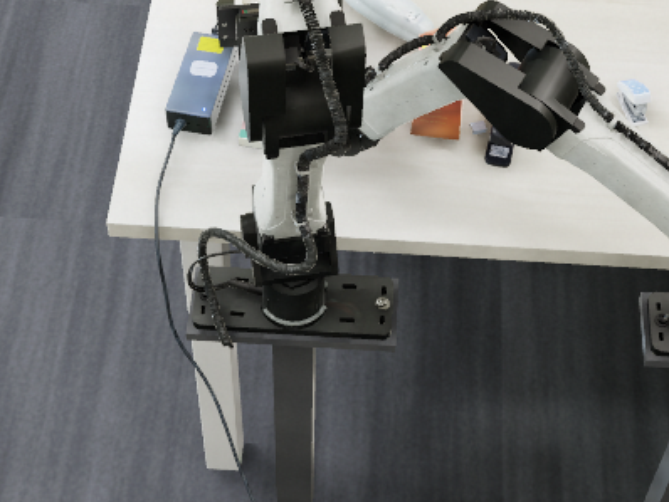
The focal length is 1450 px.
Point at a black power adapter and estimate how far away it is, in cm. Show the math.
Location: (205, 103)
Opposite edges: (176, 73), (226, 90)
Size in pixels = sqrt((226 - 176)^2 + (90 - 73)^2) = 53 px
True size: about 6.0 cm
Depth = focal length * true size / size in pixels = 1450 * 6.0 / 53 = 164.2 cm
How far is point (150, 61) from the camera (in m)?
1.695
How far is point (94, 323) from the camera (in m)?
2.301
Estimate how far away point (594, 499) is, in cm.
214.9
